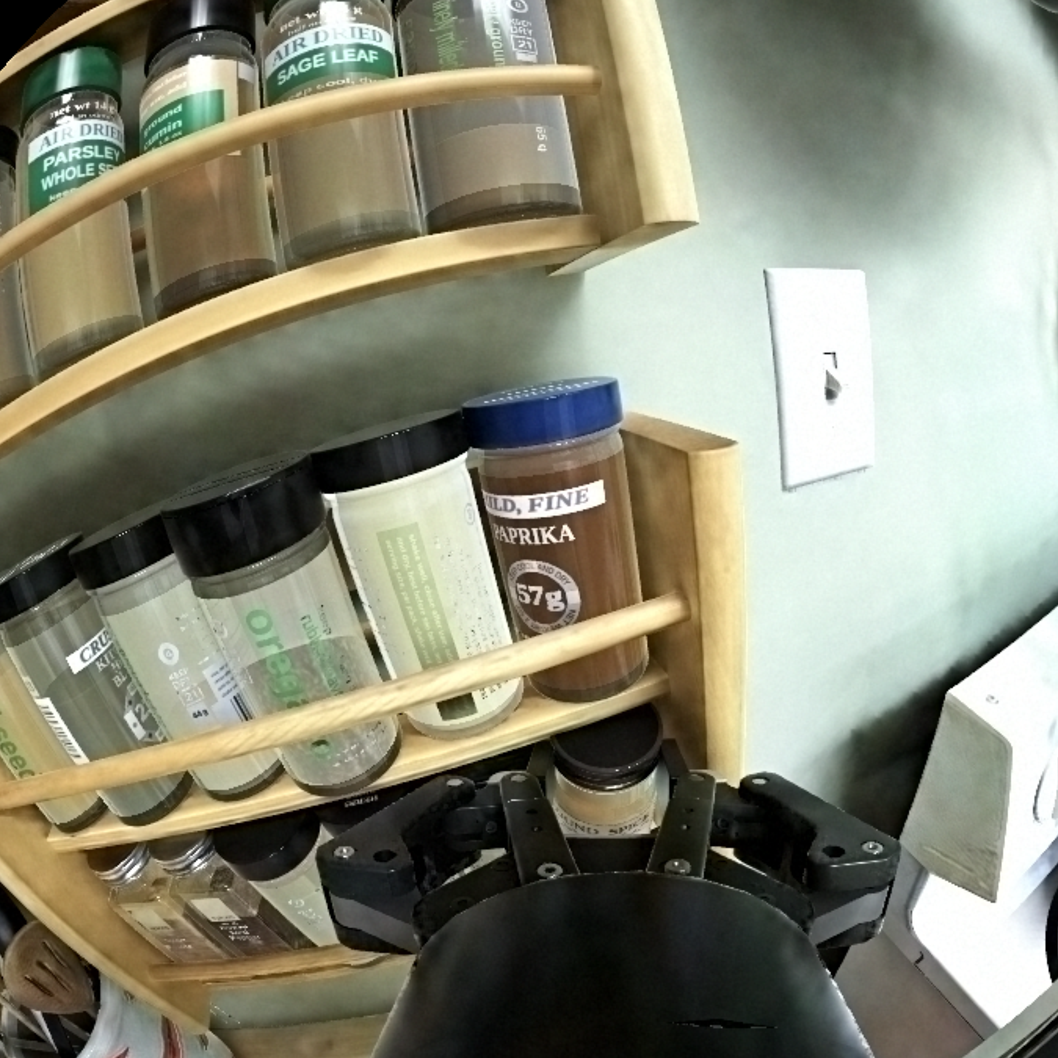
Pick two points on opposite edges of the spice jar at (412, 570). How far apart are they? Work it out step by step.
Actual size ≈ 4.4 cm
Endpoints: (355, 587), (487, 548)
Apparent size = sqrt((487 - 355)^2 + (587 - 548)^2) = 138 px
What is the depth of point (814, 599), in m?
0.31
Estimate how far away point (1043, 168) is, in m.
0.25
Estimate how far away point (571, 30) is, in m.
0.10
